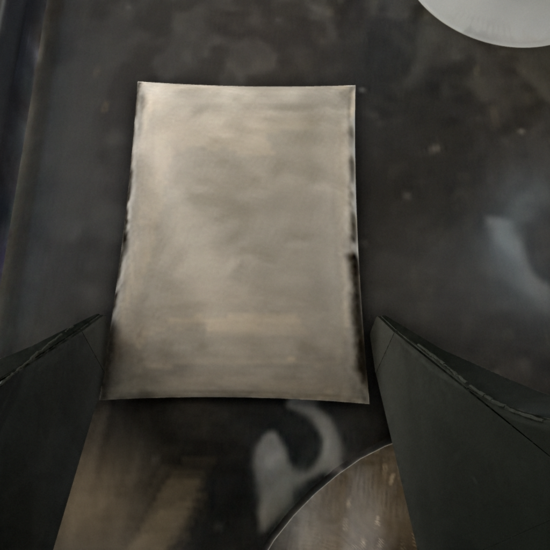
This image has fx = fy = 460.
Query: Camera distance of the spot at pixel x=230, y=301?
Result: 14.7 centimetres
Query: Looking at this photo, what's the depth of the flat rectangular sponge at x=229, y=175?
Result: 16.0 centimetres
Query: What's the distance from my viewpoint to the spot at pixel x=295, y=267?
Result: 15.0 centimetres
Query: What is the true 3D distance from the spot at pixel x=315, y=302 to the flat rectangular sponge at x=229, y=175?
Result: 5.4 centimetres
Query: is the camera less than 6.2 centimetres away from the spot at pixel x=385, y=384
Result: no
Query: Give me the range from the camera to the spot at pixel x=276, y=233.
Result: 15.4 centimetres
